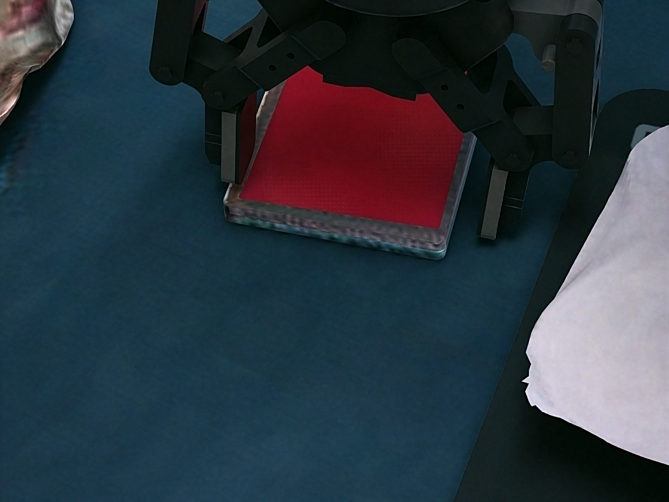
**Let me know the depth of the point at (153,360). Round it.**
0.58 m.

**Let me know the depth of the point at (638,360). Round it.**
0.52 m.

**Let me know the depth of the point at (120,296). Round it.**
0.60 m.

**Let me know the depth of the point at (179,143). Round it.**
0.65 m.

